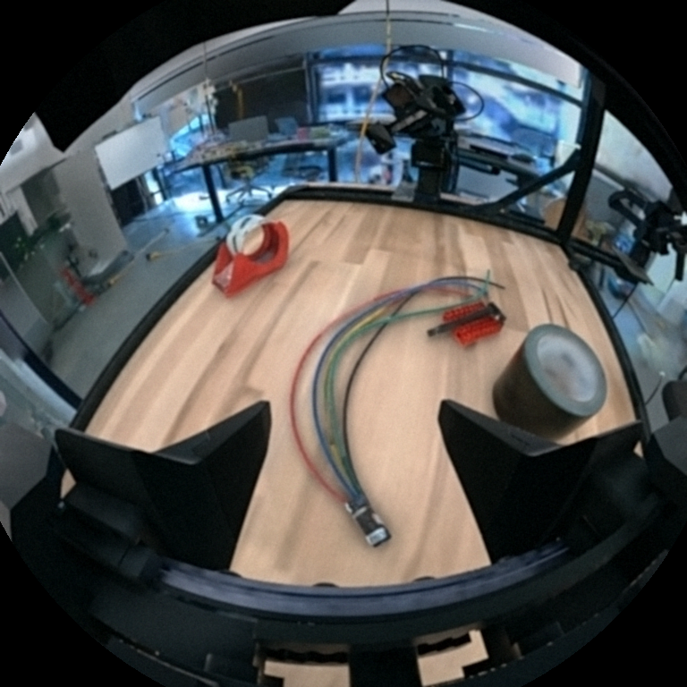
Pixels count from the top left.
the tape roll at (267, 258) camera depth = 16.5 inches
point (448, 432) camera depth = 3.7 inches
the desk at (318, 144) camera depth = 56.3 inches
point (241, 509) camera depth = 2.7 inches
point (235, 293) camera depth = 14.8 inches
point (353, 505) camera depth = 7.1 inches
